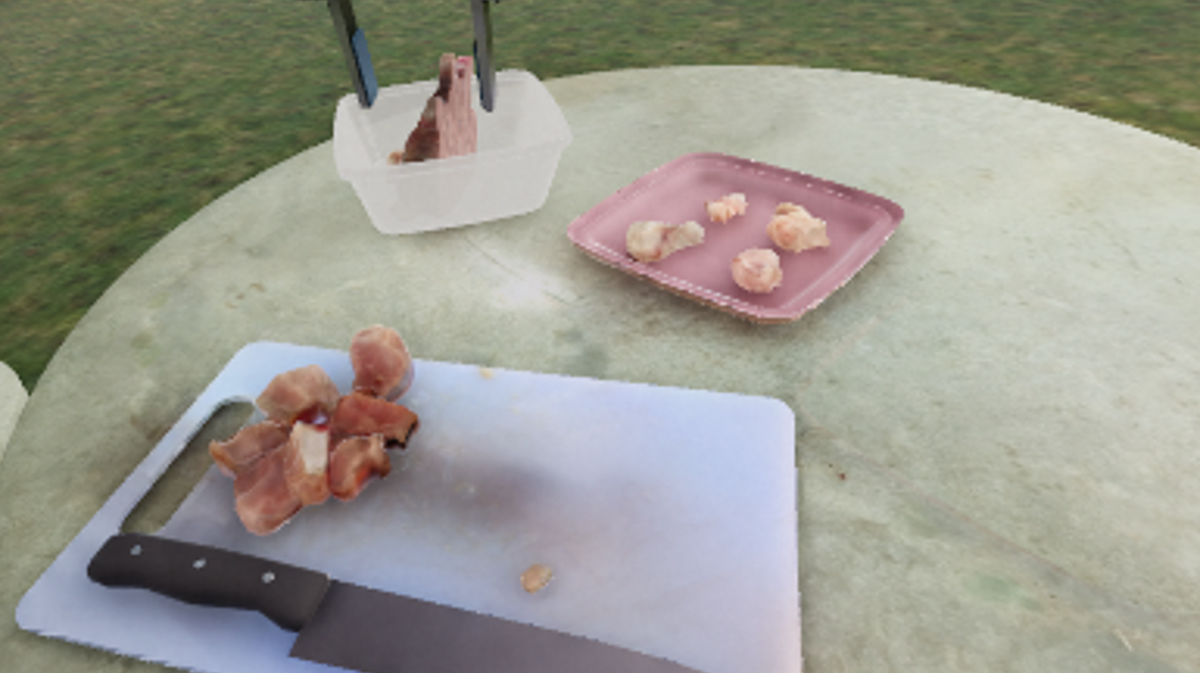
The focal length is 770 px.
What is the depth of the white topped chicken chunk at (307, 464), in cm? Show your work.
Physical size ~ 3.7 cm
Endpoints: (305, 507), (310, 423)
Apparent size = sqrt((310 - 305)**2 + (507 - 423)**2) = 84 px
Distance = focal length * physical size / apparent size = 770 * 3.7 / 84 = 33.9 cm
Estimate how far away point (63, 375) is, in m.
0.453
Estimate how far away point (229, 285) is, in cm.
52.2
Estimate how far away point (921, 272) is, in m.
0.469
